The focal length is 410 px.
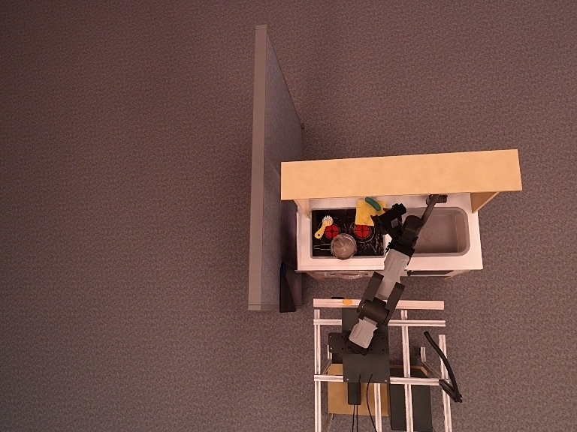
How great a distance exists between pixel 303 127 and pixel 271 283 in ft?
3.823

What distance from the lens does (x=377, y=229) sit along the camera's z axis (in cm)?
145.5

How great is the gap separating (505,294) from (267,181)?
1346 mm

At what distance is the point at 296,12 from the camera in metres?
2.559

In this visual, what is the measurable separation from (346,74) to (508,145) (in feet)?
3.151

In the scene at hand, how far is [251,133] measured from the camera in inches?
96.00

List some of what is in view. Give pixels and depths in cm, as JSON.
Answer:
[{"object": "silver metal pot", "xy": [342, 244], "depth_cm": 155.9}]

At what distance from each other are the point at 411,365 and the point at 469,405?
0.304m

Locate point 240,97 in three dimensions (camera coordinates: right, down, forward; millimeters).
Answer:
(-288, -719, 2503)

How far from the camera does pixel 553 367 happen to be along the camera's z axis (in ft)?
6.280

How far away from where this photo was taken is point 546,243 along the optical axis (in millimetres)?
2030

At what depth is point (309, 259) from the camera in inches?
62.03

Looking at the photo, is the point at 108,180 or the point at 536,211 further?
the point at 108,180

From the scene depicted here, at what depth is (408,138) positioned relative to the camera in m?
2.265

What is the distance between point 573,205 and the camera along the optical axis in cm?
204.5

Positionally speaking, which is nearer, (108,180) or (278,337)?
(278,337)

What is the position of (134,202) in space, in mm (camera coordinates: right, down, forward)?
(-918, -79, 2478)

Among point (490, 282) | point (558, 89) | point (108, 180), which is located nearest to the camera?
point (490, 282)
